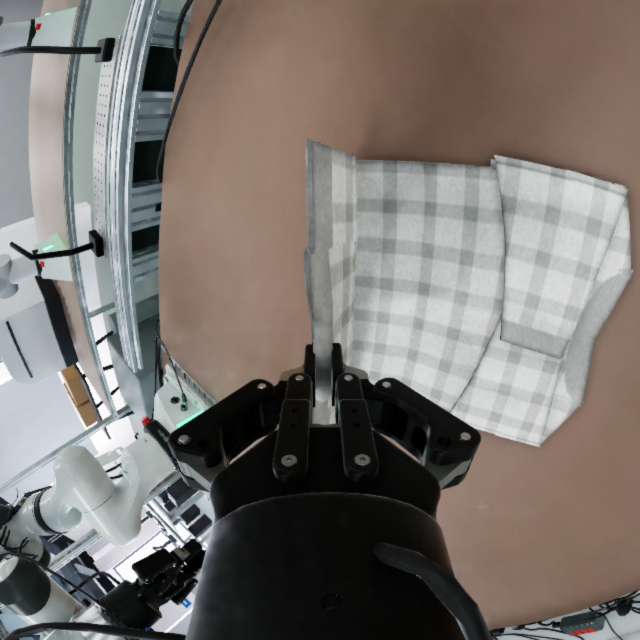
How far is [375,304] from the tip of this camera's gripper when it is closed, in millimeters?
152

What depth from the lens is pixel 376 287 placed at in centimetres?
33.1

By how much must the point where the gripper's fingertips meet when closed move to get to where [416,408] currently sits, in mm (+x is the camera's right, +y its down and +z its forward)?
(40, 16, -69)

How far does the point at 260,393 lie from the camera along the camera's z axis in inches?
5.78

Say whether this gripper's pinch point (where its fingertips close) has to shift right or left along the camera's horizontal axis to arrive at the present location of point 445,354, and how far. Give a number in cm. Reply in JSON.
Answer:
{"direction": "right", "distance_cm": 13.3}

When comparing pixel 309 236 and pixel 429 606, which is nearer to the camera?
pixel 429 606

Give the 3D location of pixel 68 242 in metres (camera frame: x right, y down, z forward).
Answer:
(-1.091, -0.336, 1.079)

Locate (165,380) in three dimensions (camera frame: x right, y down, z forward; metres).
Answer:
(-0.397, 0.156, 0.757)

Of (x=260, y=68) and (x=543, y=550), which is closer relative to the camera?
(x=260, y=68)

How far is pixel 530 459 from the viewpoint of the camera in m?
0.312

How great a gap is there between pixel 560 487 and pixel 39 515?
0.975 metres

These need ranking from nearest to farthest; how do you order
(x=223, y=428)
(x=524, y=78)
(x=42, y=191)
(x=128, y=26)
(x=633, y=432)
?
(x=223, y=428) < (x=524, y=78) < (x=633, y=432) < (x=128, y=26) < (x=42, y=191)

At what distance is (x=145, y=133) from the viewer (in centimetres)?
58.4

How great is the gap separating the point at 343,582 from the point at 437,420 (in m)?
0.090

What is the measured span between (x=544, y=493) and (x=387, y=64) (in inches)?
21.12

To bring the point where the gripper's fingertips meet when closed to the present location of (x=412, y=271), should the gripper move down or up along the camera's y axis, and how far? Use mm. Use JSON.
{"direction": "up", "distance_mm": 72}

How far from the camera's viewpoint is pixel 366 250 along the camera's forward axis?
316 millimetres

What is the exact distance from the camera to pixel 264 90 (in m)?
0.324

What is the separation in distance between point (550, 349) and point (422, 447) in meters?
0.203

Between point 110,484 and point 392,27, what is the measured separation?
2.846 feet

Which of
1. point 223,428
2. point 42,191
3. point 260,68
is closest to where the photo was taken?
point 223,428

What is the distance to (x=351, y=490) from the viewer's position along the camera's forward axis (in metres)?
0.099

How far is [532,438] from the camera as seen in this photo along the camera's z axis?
29.4 centimetres

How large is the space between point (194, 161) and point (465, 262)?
418 millimetres

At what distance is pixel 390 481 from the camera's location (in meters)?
0.102

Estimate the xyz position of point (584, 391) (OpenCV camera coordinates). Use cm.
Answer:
(27.0, 7.3, 24.7)
